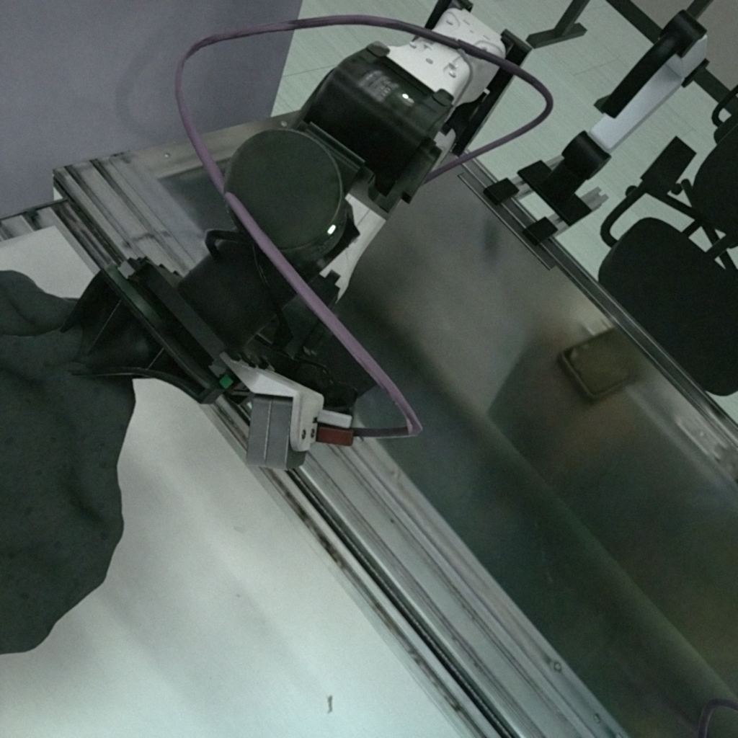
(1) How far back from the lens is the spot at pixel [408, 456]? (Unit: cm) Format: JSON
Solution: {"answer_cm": 63.9}
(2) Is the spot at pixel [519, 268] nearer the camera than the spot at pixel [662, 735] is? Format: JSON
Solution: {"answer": false}
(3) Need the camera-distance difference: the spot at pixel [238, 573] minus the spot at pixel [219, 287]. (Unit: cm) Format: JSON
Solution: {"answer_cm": 16.4}
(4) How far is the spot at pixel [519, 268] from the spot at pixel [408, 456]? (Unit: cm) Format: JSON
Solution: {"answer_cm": 38.5}
